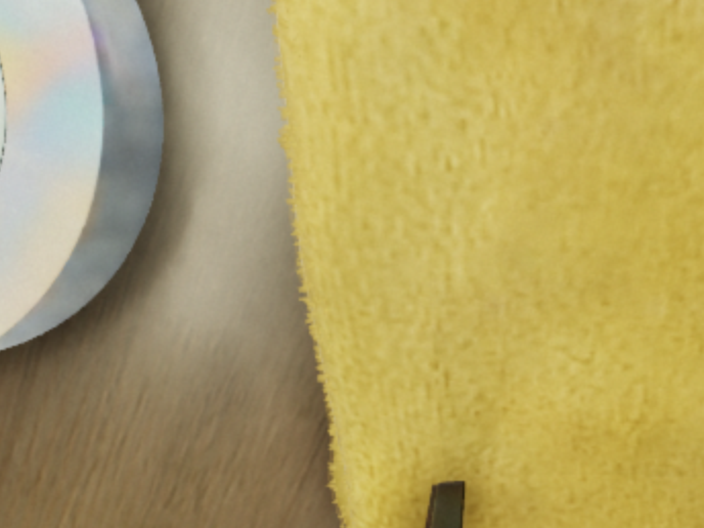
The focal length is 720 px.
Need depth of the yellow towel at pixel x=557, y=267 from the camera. Around 132 mm
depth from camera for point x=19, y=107 Around 149 mm
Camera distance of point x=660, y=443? Around 144 mm
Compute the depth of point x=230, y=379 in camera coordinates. Around 174 mm
